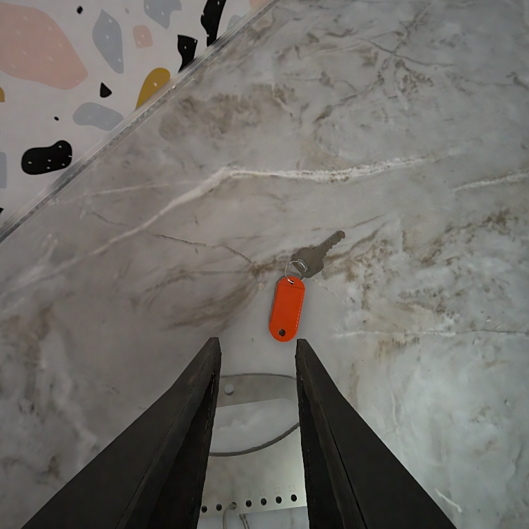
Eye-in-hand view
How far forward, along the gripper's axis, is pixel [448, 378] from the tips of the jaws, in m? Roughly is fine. 0.02 m
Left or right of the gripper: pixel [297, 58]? right
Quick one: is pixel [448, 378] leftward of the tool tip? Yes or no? no
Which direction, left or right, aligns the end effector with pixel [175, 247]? left
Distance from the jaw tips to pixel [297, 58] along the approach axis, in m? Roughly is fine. 0.24 m
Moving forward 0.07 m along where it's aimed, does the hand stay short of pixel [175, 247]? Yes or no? yes
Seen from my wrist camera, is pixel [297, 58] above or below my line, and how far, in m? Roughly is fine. 0.15 m up
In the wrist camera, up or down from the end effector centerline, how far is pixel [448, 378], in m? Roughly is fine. 0.06 m down
